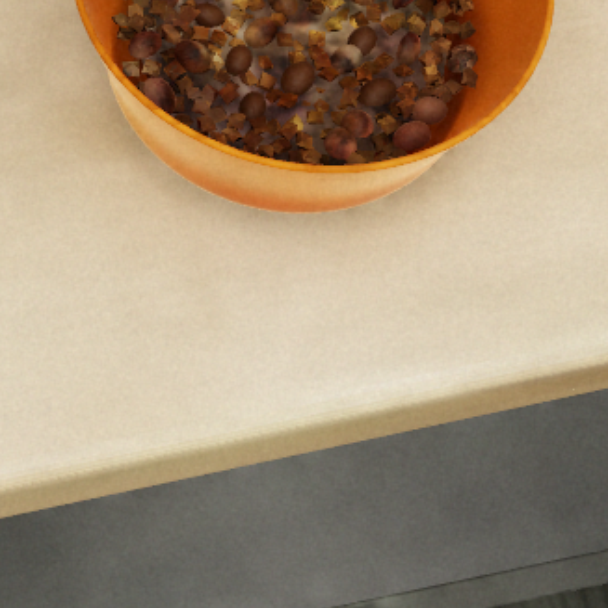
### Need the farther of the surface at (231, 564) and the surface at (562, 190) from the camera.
surface at (231, 564)

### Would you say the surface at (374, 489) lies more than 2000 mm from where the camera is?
No

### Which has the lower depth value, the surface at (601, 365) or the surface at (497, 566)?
surface at (601, 365)

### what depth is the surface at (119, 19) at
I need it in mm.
325

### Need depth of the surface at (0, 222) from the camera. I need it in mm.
318

